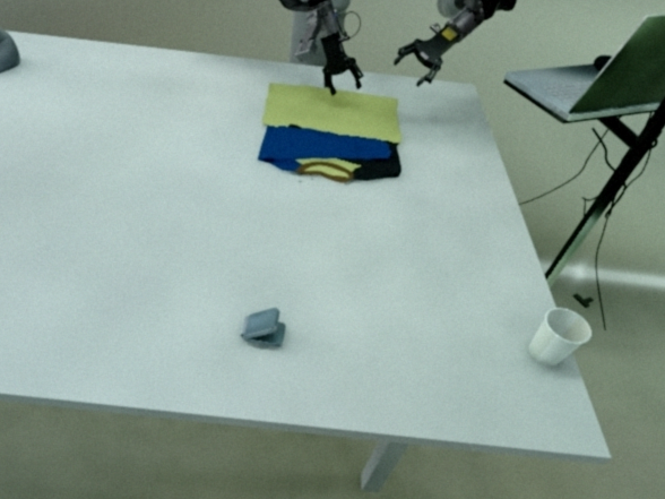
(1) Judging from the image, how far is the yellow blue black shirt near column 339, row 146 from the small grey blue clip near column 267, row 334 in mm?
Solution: 601 millimeters
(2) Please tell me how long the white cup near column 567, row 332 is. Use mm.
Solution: 99 millimeters
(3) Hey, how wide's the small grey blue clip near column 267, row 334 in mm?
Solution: 73 millimeters
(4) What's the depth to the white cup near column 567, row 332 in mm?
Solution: 821 millimeters
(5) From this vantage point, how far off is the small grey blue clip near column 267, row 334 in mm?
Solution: 811 millimeters
